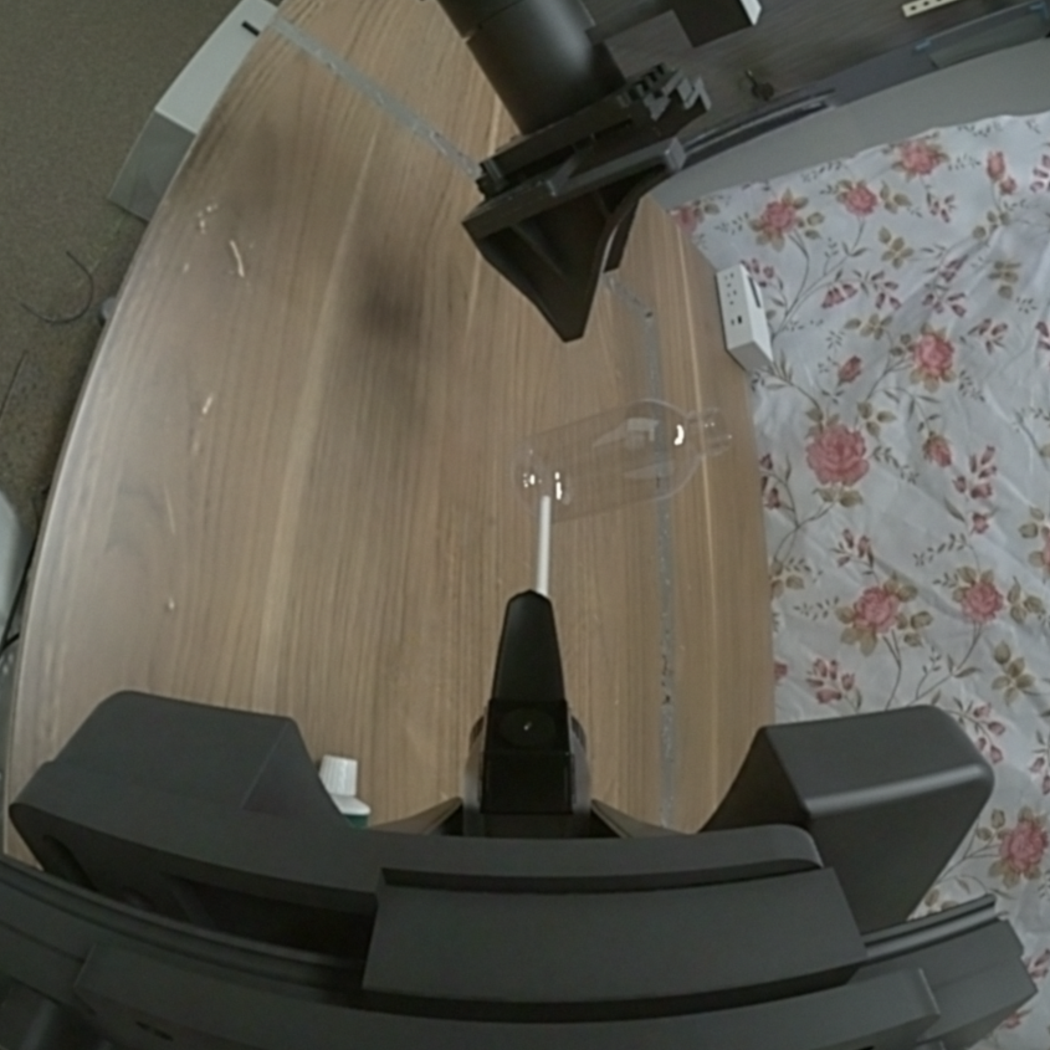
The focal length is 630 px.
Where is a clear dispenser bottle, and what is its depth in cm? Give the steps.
Location: (603, 480)
Endpoints: (510, 484), (729, 429)
Span in the image = sqrt((729 - 510)^2 + (484 - 429)^2) = 226 px
True span ≈ 13.9 cm
Distance = focal length * true span / span in the image = 630 * 13.9 / 226 = 38.7 cm
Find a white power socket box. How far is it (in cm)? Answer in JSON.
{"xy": [737, 321], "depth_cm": 80.3}
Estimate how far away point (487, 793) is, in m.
0.092
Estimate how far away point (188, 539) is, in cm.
24.0
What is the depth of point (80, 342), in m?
0.918
